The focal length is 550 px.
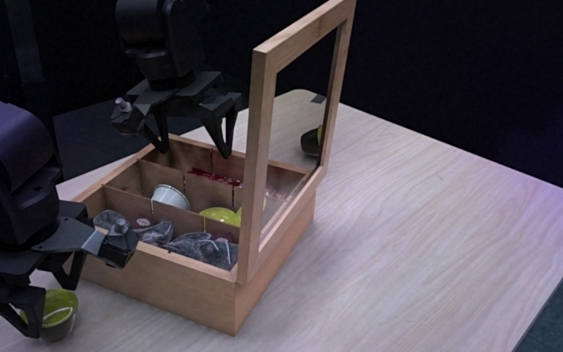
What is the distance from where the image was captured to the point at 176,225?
630mm

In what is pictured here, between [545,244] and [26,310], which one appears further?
[545,244]

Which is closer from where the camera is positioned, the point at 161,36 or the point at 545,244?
the point at 161,36

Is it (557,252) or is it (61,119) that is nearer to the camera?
(557,252)

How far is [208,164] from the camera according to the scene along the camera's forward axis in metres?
0.751

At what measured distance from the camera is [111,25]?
7.773ft

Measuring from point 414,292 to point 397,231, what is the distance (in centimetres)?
11.5

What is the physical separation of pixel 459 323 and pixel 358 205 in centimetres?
23.1

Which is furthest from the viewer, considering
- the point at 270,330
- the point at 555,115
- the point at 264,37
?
the point at 264,37

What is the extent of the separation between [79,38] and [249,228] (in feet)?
6.861

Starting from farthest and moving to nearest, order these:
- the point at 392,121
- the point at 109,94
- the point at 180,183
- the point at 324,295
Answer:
the point at 109,94
the point at 392,121
the point at 180,183
the point at 324,295

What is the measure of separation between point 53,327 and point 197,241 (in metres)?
0.164

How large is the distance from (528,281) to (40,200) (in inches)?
21.36

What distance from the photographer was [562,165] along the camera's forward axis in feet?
5.043

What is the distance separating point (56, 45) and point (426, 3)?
1.464m

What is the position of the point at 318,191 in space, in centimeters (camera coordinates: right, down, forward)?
(5.3, 2.2, 79.9)

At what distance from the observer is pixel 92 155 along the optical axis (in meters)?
1.578

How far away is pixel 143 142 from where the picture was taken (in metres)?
2.190

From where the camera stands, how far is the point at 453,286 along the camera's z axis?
63.8 cm

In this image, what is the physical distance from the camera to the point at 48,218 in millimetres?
460

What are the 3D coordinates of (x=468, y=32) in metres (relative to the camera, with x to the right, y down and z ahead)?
(0.551, -0.422, 1.611)

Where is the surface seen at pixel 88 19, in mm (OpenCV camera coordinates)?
(-813, -658, 2300)

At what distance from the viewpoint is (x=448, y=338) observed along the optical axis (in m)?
0.570
